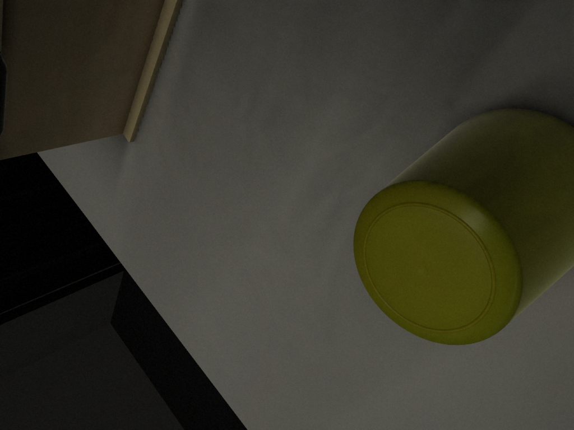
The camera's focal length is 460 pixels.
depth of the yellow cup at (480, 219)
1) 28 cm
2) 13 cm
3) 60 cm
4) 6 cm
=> 2
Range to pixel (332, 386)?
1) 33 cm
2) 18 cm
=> 1
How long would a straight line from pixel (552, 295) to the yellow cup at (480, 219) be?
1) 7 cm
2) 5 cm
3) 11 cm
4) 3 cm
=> 3
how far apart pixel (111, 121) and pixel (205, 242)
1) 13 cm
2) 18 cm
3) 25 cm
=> 1
